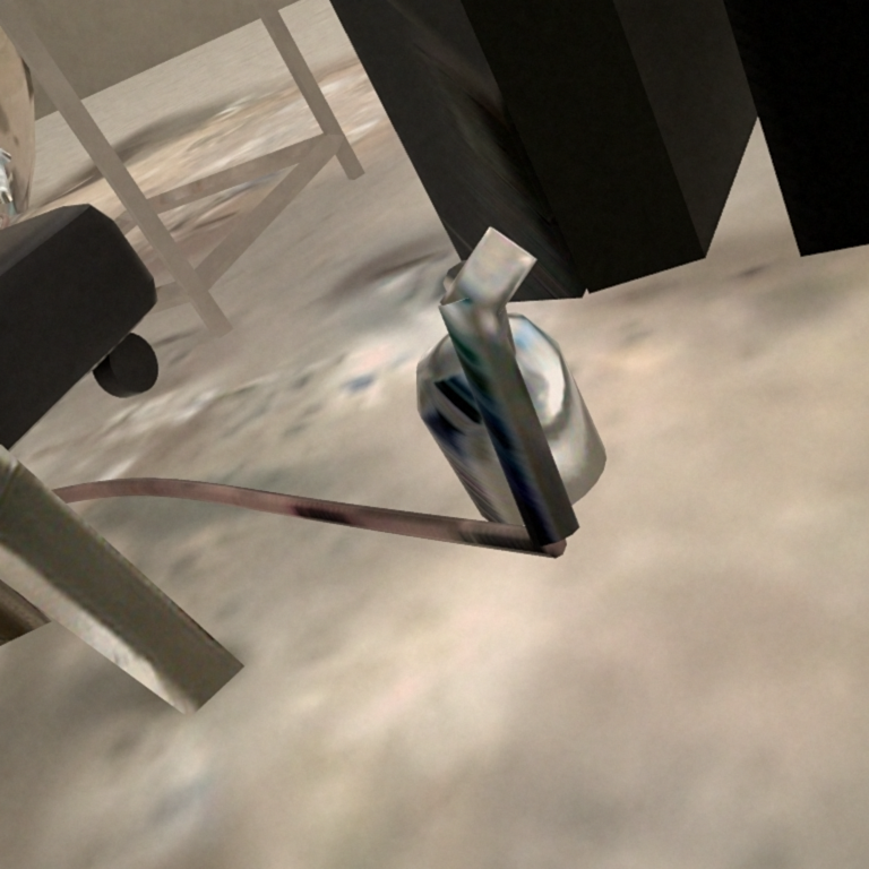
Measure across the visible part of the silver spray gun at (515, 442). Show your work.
Actual size: about 17.0 cm
Endpoints: (452, 267), (552, 544)
Size in pixels = sqrt((552 - 452)^2 + (544 - 267)^2) = 294 px
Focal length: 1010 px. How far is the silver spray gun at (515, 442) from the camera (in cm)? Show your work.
Distance from the camera = focal length * actual size / size in pixels = 1010 * 17.0 / 294 = 58.4 cm
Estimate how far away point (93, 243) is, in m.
1.027
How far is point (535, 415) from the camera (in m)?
0.584
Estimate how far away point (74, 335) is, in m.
0.984
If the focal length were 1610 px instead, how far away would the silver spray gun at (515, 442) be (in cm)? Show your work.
Distance from the camera = focal length * actual size / size in pixels = 1610 * 17.0 / 294 = 93.1 cm
